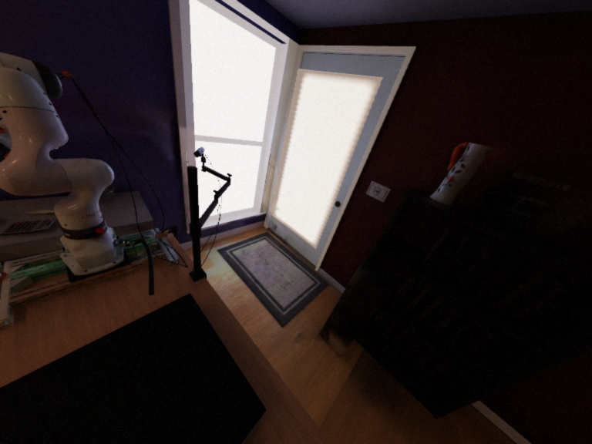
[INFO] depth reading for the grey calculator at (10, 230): 83.1 cm
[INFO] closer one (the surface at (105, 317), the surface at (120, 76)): The surface at (105, 317)
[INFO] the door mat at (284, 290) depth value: 183.1 cm
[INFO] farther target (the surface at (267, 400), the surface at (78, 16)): The surface at (78, 16)
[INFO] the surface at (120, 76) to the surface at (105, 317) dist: 132.8 cm
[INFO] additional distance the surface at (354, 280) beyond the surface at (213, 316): 45.0 cm
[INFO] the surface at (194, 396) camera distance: 46.3 cm
